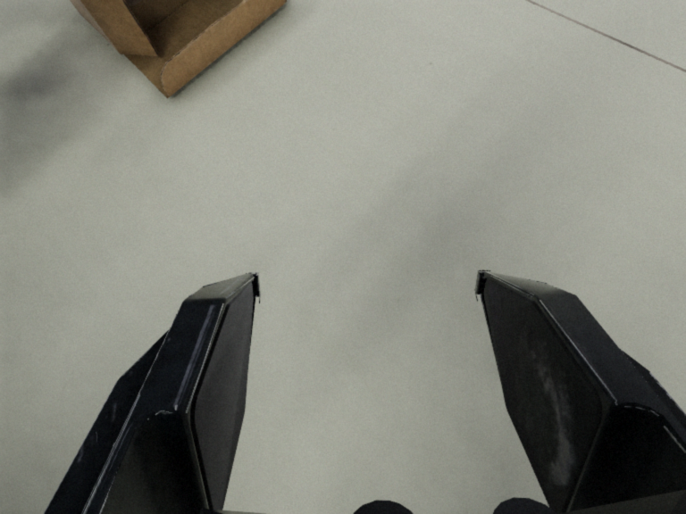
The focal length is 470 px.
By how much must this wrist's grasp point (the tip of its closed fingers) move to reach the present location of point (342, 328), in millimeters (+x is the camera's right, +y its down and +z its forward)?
(-6, 27, 105)

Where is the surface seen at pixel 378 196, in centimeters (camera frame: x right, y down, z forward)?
(1.8, -3.1, 24.1)

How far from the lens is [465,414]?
19.3 cm

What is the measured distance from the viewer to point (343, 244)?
0.769 ft

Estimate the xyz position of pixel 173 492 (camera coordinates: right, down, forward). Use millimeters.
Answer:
(-24, 33, 66)

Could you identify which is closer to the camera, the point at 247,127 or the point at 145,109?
the point at 247,127

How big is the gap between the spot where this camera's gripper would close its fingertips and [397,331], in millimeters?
104

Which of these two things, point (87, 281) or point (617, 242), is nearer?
point (617, 242)

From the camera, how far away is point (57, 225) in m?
0.278

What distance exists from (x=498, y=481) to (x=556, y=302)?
130 millimetres

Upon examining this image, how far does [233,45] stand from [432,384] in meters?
0.242

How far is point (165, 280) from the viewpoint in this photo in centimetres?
24.7

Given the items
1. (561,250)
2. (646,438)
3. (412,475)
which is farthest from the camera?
(561,250)

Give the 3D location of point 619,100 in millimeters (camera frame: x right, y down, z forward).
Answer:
(138, -78, 235)

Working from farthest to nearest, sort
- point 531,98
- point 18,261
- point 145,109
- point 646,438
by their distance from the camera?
point 145,109, point 18,261, point 531,98, point 646,438

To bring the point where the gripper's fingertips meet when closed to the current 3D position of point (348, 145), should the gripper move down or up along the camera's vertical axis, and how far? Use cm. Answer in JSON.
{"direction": "up", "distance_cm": 6.7}

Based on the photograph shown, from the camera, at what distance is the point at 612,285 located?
201 mm

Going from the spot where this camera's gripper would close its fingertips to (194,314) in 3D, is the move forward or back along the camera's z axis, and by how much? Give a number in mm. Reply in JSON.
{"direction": "back", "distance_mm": 36}

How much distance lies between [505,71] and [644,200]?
0.099 m

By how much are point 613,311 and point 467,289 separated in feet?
0.195

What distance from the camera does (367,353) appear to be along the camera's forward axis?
21.1 cm

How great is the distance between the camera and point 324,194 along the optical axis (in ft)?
0.814

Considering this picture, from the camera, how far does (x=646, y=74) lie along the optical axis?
23.7cm

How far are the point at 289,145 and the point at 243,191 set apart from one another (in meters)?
0.037

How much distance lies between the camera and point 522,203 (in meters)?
0.223

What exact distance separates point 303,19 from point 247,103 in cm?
7.1

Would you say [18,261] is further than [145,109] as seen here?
No
